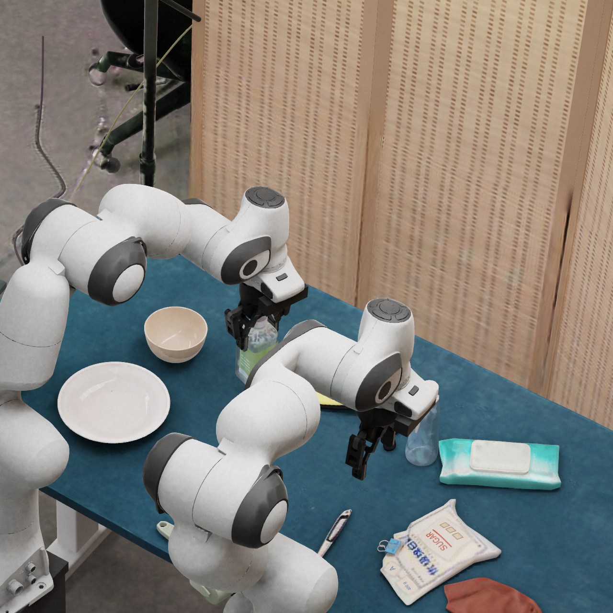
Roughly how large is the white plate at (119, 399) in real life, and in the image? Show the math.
Physical size ≈ 20.3 cm
Edge pixels: (57, 402), (170, 402)
Size in the image = 170 − 57 = 113 px
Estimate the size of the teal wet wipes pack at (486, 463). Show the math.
Physical size ≈ 21.1 cm
Edge pixels: (441, 460), (558, 468)
Size in the image = √((558 − 441)² + (468 − 460)²) = 117 px
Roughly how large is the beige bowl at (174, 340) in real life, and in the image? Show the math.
Physical size ≈ 11.4 cm
Edge pixels: (145, 334), (206, 334)
Size in the image = 206 − 145 = 61 px
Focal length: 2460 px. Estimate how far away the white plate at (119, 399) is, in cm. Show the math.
Distance from the camera = focal length × physical size ÷ size in the image = 2460 × 20.3 ÷ 113 = 441.9 cm
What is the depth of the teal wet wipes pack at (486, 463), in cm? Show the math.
Distance from the camera = focal length × physical size ÷ size in the image = 2460 × 21.1 ÷ 117 = 443.6 cm
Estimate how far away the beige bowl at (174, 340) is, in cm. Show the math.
Distance from the camera = focal length × physical size ÷ size in the image = 2460 × 11.4 ÷ 61 = 459.7 cm
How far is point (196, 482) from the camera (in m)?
3.44
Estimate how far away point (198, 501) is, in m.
3.44
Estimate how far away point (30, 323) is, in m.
3.80
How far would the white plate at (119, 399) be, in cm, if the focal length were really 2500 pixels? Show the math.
Distance from the camera = focal length × physical size ÷ size in the image = 2500 × 20.3 ÷ 113 = 449.1 cm
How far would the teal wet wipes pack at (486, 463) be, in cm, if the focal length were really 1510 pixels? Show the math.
Distance from the camera = focal length × physical size ÷ size in the image = 1510 × 21.1 ÷ 117 = 272.3 cm
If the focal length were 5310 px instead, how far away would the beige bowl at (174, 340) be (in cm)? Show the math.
Distance from the camera = focal length × physical size ÷ size in the image = 5310 × 11.4 ÷ 61 = 992.4 cm
